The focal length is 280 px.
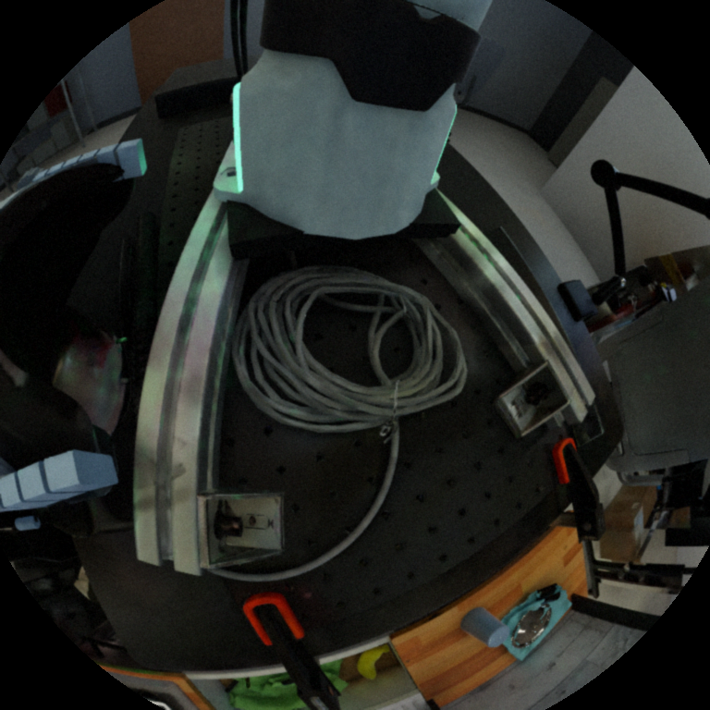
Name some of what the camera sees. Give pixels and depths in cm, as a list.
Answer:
- light blue cup (487, 630): 20.6 cm
- teal cloth (511, 617): 25.0 cm
- grey cable (296, 572): 12.6 cm

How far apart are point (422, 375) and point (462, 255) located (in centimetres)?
10.7

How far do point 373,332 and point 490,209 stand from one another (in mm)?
291

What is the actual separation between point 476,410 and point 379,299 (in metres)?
0.112

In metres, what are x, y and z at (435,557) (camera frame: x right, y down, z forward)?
(0.055, 0.139, 0.149)

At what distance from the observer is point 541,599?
0.258 m

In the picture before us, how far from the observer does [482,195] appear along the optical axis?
1.095 feet

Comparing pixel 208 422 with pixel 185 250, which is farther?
pixel 185 250

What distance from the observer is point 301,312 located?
0.550 feet

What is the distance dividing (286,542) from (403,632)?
306 mm

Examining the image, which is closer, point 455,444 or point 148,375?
point 148,375

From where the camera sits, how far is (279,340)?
160 millimetres

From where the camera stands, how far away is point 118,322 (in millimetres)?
173

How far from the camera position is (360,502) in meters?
0.156

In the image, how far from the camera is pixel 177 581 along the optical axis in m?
0.118

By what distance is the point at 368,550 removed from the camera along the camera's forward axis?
0.475 ft

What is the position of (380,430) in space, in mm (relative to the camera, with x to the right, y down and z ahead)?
(16, 49, 175)

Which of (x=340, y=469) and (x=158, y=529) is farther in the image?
(x=340, y=469)
